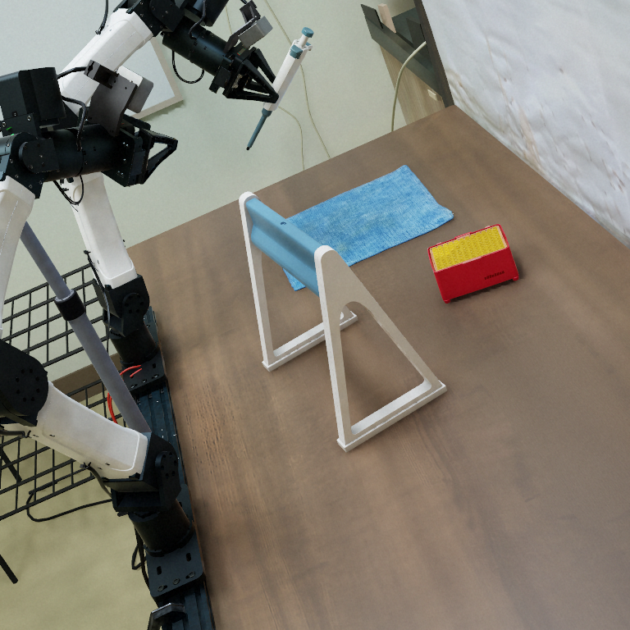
The blue cloth @ (x=390, y=207) has a depth from the camera of 2.06m.
The surface at (x=124, y=414) sits 1.56m from the camera.
The blue cloth @ (x=390, y=207) and the surface at (x=576, y=96) are 0.49m apart.
The depth at the surface at (x=471, y=312) is 1.67m.
The estimated depth of the surface at (x=576, y=96) from the camera is 1.66m.
The z-distance from the camera to the surface at (x=591, y=483) is 1.28m.
